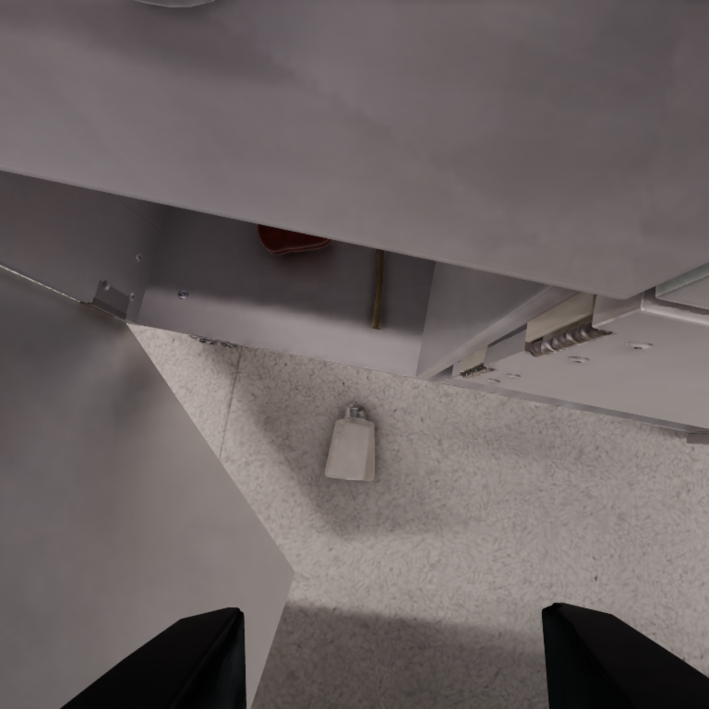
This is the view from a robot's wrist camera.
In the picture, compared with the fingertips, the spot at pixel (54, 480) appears higher.
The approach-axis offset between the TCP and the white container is 351 millimeters.
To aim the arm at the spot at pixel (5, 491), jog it 122 millimeters to the left and 7 millimeters up.
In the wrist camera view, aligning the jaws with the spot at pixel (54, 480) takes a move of 124 millimeters to the left and 3 millimeters up.
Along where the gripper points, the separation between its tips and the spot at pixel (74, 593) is 64 millimeters.
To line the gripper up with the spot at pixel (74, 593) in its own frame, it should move 99 millimeters to the left and 25 millimeters down.
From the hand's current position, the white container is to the left.
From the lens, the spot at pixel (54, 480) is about 164 millimeters away.
